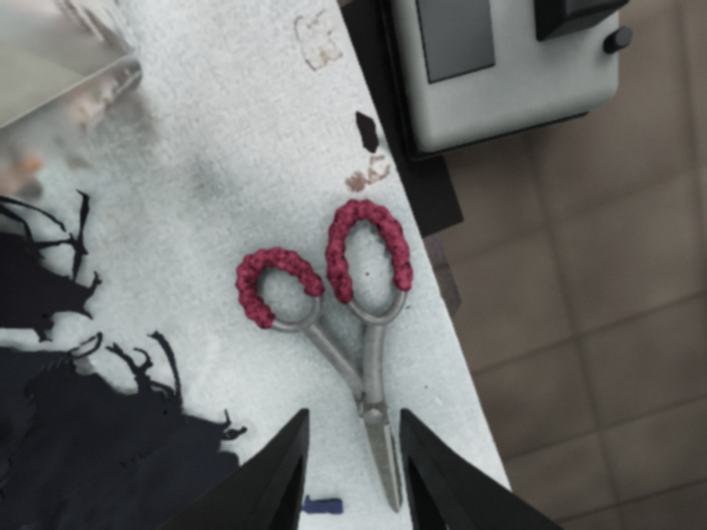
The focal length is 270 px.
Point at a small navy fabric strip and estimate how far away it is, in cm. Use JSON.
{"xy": [311, 504], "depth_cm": 18.6}
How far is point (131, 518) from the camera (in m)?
0.15
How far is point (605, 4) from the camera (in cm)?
49.8
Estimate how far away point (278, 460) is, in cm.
6.4
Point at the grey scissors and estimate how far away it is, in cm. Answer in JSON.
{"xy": [383, 450], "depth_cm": 16.7}
